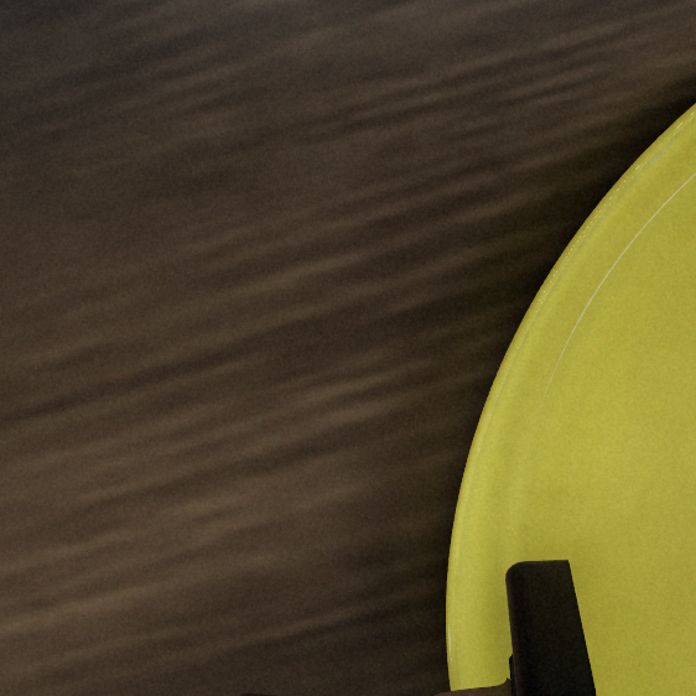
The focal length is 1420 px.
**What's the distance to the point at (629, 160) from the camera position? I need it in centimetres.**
20.6 centimetres

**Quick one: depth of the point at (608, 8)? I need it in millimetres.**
200 millimetres

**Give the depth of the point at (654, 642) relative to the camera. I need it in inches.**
8.6 inches

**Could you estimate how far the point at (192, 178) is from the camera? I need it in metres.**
0.201 metres

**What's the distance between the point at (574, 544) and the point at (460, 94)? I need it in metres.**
0.070 metres

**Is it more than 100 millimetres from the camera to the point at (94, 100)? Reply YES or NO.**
YES

